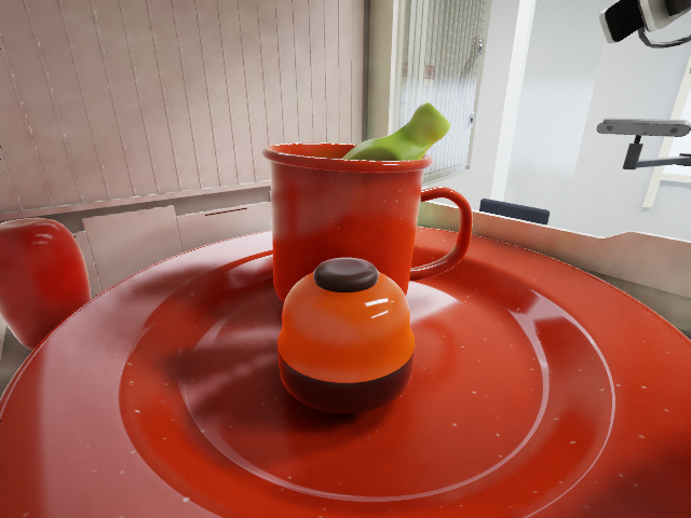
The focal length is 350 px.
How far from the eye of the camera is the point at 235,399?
13.6cm

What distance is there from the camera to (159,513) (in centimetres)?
8.0

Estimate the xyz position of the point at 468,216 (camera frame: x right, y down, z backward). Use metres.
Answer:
(0.065, -0.023, -0.187)

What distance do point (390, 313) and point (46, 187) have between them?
19.9 cm

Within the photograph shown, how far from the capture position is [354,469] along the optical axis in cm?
10.9

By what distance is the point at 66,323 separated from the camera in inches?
5.82

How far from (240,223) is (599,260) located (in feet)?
0.768

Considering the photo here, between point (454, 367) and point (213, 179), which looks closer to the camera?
point (454, 367)

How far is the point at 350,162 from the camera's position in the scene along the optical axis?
0.469 ft

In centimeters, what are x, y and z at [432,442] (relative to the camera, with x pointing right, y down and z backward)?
(2.9, 6.2, -11.7)

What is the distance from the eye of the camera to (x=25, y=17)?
0.168 metres

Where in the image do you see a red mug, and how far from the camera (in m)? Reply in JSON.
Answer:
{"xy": [330, 225], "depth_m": 0.157}

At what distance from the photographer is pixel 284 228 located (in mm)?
170

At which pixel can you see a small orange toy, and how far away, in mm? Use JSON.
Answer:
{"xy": [371, 342], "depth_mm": 112}

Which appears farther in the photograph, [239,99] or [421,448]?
[239,99]

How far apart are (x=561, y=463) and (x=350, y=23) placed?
307 mm

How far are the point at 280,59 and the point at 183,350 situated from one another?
206 millimetres

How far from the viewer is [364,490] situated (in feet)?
0.337

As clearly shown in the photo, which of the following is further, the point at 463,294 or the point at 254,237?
the point at 254,237
